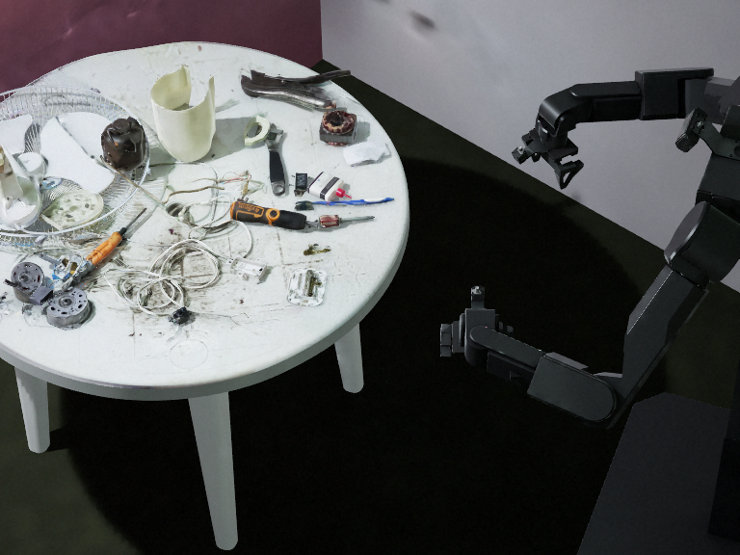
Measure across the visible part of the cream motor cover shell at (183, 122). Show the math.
True size ≈ 22.5 cm
Endpoints: (182, 64), (184, 161)
Size in pixels = √((184 − 182)² + (161 − 64)²) = 97 px
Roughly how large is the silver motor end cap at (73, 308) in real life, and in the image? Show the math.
True size ≈ 9.9 cm
Endpoints: (47, 308), (92, 308)
Size in pixels = 92 − 47 = 45 px
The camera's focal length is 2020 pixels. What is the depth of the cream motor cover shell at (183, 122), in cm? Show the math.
Depth = focal length × true size ÷ size in pixels = 2020 × 22.5 ÷ 97 = 468.6 cm
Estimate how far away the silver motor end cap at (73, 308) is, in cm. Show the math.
Depth = focal length × true size ÷ size in pixels = 2020 × 9.9 ÷ 45 = 444.4 cm
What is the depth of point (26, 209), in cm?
447.8
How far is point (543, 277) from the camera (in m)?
5.497
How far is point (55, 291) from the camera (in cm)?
438.9
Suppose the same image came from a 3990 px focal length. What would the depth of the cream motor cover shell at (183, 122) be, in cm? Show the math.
Depth = focal length × true size ÷ size in pixels = 3990 × 22.5 ÷ 97 = 925.5 cm
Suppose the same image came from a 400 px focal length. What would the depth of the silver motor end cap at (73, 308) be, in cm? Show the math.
Depth = focal length × true size ÷ size in pixels = 400 × 9.9 ÷ 45 = 88.0 cm
